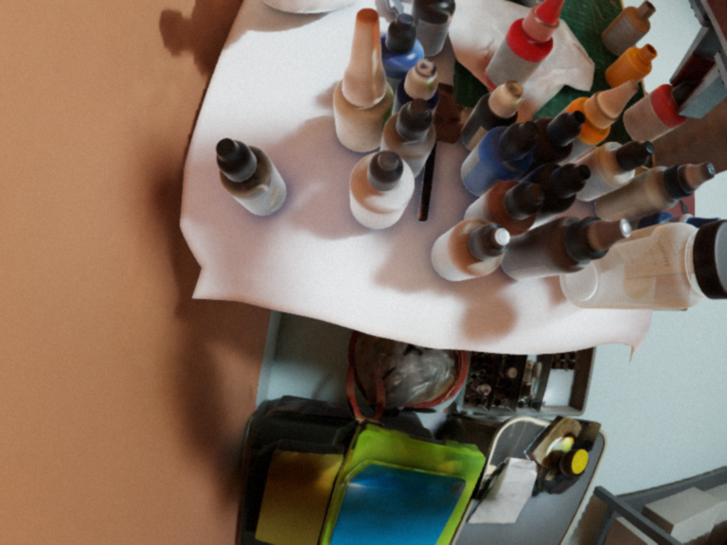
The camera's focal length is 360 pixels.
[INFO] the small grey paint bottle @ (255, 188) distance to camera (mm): 204
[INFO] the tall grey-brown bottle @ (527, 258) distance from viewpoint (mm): 214
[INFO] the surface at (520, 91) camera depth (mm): 190
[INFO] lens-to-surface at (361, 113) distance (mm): 208
